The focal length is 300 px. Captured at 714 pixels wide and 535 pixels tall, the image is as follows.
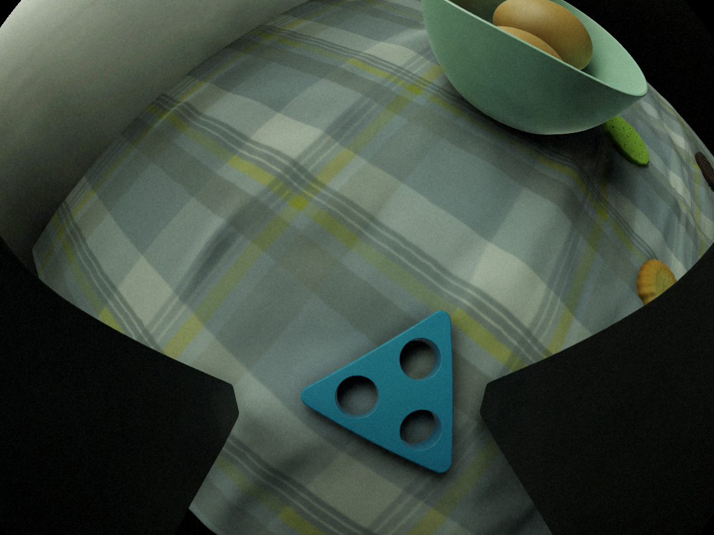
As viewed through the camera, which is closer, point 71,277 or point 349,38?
point 71,277

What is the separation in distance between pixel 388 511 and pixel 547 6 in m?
0.23

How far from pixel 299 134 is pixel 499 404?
0.12m

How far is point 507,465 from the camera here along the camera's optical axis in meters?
0.08

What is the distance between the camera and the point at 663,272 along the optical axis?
90 mm

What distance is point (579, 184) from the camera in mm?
108

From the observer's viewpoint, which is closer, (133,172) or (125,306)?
(125,306)

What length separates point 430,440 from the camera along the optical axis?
8.1 centimetres

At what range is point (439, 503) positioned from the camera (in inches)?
3.00

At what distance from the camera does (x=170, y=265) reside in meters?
0.10

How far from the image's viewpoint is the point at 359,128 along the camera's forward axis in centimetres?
12.4

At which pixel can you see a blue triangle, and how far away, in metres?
(410,391), 0.082 metres

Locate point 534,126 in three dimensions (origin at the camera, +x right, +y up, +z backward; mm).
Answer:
(78, 63, -105)

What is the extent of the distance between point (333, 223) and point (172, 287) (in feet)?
0.22

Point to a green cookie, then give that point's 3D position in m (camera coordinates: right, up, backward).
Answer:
(626,146), at (0.170, 0.078, -0.123)

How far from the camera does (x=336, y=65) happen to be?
0.453 ft

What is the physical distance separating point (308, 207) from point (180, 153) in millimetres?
78

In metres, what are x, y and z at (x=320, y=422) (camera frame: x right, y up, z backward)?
(-0.011, -0.048, -0.083)
